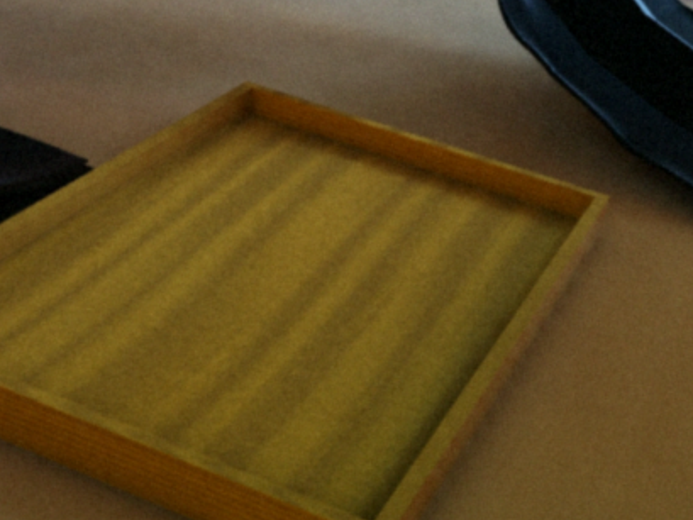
quick check: the surface at x=199, y=163 or the surface at x=61, y=11 closer to cam? Return JSON.
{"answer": "surface at x=199, y=163"}
quick check: the surface at x=524, y=75 or the surface at x=44, y=165 closer to cam? Return JSON.
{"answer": "surface at x=44, y=165"}
quick check: the surface at x=409, y=27 or the surface at x=295, y=236 closer to cam? Return JSON.
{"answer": "surface at x=295, y=236"}
depth from camera for the surface at x=251, y=134
Answer in cm. A rough figure will do. Return JSON.
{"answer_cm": 86}
How long would a straight line from the surface at x=524, y=75 to the surface at x=61, y=11 be? Answer in cm. A rough figure will do. Return JSON.
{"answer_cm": 37}
